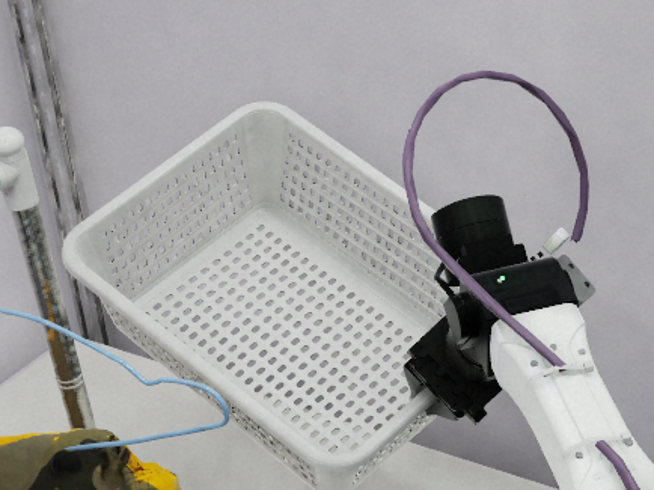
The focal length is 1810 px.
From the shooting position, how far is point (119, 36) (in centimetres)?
186.0

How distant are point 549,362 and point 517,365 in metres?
0.026

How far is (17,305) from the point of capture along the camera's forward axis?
1.987 meters

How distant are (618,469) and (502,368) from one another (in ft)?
0.476

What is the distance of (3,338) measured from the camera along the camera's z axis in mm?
1980

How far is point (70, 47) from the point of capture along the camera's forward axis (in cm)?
191.4

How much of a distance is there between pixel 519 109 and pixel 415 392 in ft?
0.925

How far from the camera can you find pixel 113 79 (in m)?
1.896

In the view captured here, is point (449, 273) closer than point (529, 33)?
Yes

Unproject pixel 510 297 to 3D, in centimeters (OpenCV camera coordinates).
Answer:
(12.6, 3.6, 124.2)

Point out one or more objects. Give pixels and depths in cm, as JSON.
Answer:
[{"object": "white plastic basket", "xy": [253, 140], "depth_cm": 168.3}, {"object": "blue hanger", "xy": [137, 376], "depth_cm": 129.0}]

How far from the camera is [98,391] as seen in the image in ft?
6.411

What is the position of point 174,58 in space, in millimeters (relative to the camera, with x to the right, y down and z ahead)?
(-151, -185, 1827)

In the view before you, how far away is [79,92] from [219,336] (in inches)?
16.74

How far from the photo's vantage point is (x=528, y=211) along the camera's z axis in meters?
1.639

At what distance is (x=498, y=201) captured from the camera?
134.9 centimetres
